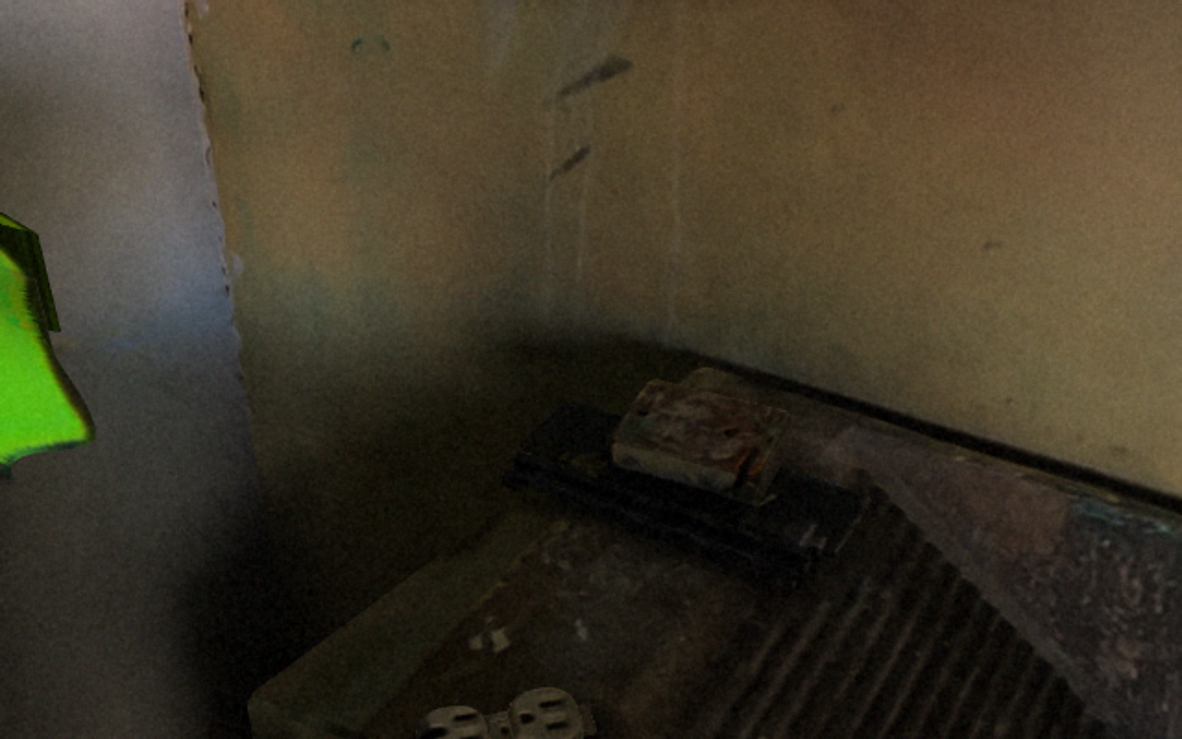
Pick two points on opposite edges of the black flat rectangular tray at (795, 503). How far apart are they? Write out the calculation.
True span ≈ 18.8 cm
Edges: (522, 440), (842, 546)
Span in the image = √((842 − 522)² + (546 − 440)²) = 337 px
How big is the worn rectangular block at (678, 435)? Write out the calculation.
True span ≈ 9.1 cm
Edges: (619, 419), (781, 463)
Span in the image = √((781 − 619)² + (463 − 419)²) = 168 px
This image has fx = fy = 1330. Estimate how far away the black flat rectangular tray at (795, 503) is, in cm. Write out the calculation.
Distance from the camera = focal length × true span / span in the image = 1330 × 18.8 / 337 = 74.2 cm
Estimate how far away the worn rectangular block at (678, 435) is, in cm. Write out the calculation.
Distance from the camera = focal length × true span / span in the image = 1330 × 9.1 / 168 = 72.0 cm
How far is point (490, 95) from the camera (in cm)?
83.1
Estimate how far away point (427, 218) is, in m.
0.907
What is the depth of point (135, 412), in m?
1.014
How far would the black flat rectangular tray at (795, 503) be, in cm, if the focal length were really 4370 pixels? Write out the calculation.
Distance from the camera = focal length × true span / span in the image = 4370 × 18.8 / 337 = 243.8 cm
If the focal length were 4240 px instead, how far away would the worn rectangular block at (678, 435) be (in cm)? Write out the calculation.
Distance from the camera = focal length × true span / span in the image = 4240 × 9.1 / 168 = 229.7 cm
